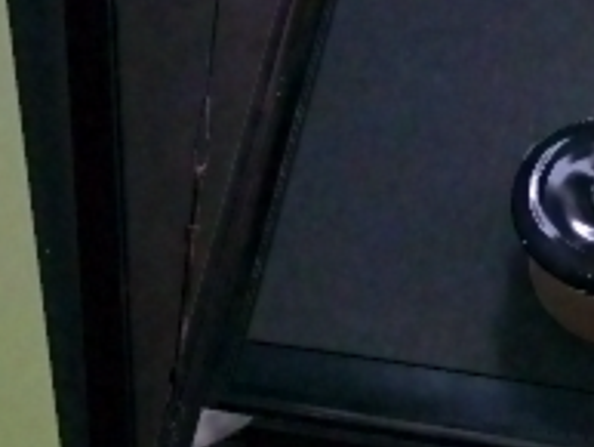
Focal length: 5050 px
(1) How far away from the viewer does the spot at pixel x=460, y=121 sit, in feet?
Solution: The spot at pixel x=460, y=121 is at a depth of 9.3 feet.
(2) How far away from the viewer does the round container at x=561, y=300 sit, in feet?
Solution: The round container at x=561, y=300 is at a depth of 8.9 feet.
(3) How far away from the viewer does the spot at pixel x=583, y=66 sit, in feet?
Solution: The spot at pixel x=583, y=66 is at a depth of 9.4 feet.
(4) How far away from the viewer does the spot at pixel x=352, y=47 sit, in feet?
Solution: The spot at pixel x=352, y=47 is at a depth of 9.4 feet.
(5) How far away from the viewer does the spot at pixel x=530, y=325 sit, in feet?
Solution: The spot at pixel x=530, y=325 is at a depth of 9.0 feet.
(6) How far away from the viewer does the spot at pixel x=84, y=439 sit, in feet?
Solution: The spot at pixel x=84, y=439 is at a depth of 8.1 feet.
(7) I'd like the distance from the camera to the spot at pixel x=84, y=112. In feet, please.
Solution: From where the picture was taken, the spot at pixel x=84, y=112 is about 7.4 feet away.
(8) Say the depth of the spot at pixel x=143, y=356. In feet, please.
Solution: The spot at pixel x=143, y=356 sits 8.5 feet from the camera.
